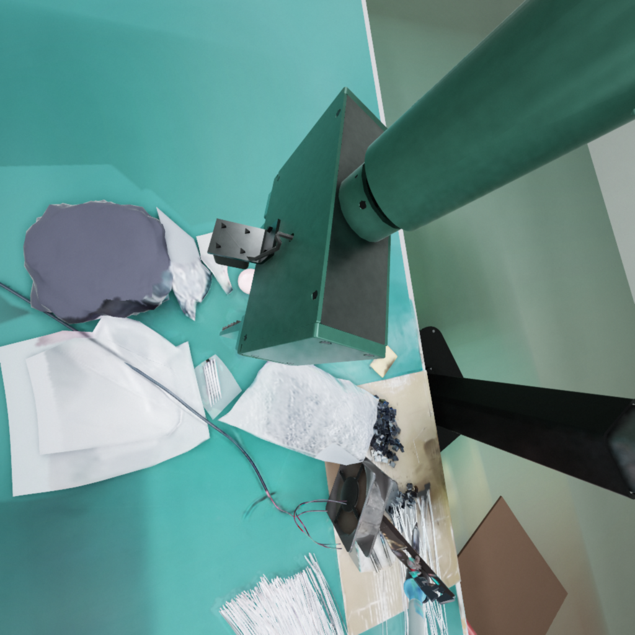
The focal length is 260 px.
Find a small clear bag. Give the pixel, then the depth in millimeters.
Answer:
(221, 389), 488 millimeters

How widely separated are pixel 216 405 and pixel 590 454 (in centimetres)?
72.6

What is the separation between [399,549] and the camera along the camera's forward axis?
15.70 inches

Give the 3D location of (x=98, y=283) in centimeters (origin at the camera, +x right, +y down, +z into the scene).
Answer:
(-34.5, -5.3, 41.3)

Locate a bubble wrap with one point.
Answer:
(298, 404)

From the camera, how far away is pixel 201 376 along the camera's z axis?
48.1 centimetres

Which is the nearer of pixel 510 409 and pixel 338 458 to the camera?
pixel 338 458

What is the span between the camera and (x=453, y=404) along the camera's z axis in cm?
81.3

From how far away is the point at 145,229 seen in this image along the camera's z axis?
0.45 m

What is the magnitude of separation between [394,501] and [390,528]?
10.9cm

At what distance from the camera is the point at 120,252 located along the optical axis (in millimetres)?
425

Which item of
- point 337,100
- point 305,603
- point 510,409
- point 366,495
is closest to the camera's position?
point 337,100

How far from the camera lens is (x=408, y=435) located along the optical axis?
58.9 centimetres

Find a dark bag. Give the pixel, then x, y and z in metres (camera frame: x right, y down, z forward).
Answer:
(80, 240), at (-0.370, -0.121, 0.411)

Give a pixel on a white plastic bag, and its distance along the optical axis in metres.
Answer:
[55, 384], 0.401 metres

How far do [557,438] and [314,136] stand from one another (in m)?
0.74

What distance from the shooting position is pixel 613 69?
60mm

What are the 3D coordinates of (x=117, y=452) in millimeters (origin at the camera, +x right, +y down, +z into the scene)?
(-322, 218, 423)

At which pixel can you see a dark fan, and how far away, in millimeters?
(361, 516), 418 millimeters

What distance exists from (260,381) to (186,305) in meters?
0.19

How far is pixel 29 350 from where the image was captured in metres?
0.41

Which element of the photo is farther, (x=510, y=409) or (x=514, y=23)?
(x=510, y=409)
